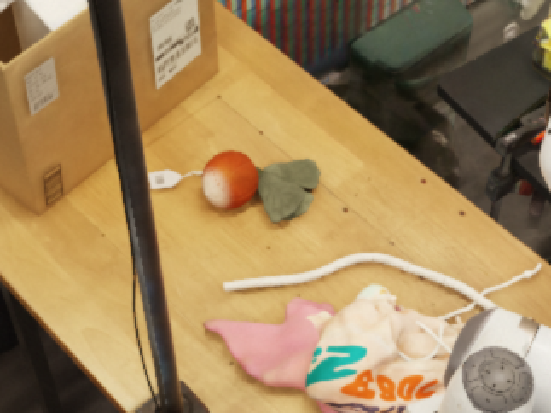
Operator: From this vantage point, how far off is the vegetable plushie located at (222, 176), in centimeters? Answer in JSON.
Robot: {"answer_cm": 178}
Operator: Give me the range from the camera to the pink cloth located at (295, 337). (in centimeters) Answer in JSON.
Robot: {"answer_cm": 164}
Operator: what depth is the peach cloth located at (371, 381) at
(in centimeters) Answer in JSON.
Robot: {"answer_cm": 158}
Operator: Which one is less deep in the scene, point (439, 147) or the thick white rope located at (246, 284)? Answer in JSON.
Robot: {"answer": "thick white rope located at (246, 284)"}
Operator: the depth at point (260, 347), in centimeters? Answer in JSON.
Robot: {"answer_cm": 165}
Operator: Distance of point (270, 125) from the lens, in centimeters? Answer in JSON.
Robot: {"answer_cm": 193}
Operator: What is the depth value of point (121, 360), in centimeters? Answer in JSON.
Robot: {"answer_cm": 167}
Operator: What's the distance between point (121, 360) and the pink cloth located at (295, 337), in centimeters? Answer in JSON.
Robot: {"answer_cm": 24}
